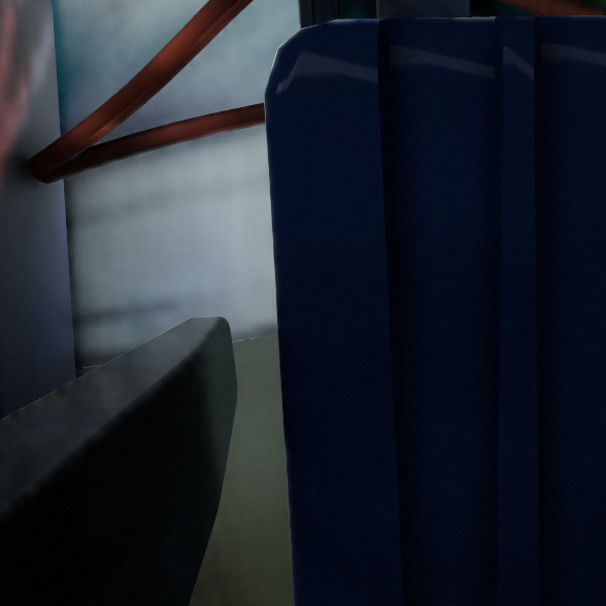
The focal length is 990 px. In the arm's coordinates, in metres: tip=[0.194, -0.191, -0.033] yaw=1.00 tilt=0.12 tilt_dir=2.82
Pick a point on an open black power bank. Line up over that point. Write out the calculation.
Open black power bank: at (22, 352)
Going straight down, the gripper lands at: (517, 282)
Gap right in the image ≈ -0.073 m
Gap up in the image ≈ -0.010 m
Image right, in the arm's axes = (cos(yaw), sin(yaw)) = (cos(1.00), sin(1.00)) = (0.540, 0.841)
Image up, in the arm's axes = (-sin(yaw), cos(yaw)) = (-0.841, 0.540)
Move = gap right × image right + gap up × image up = -0.073 × (0.540, 0.841) + (-0.010) × (-0.841, 0.540) = (-0.031, -0.067) m
Goal = tip + move = (0.194, -0.191) + (-0.031, -0.067) = (0.163, -0.258) m
Length of the move = √((-0.031)² + (-0.067)²) = 0.074 m
Lined up to begin with (within 0.02 m)? 0.074 ≥ 0.02, so no
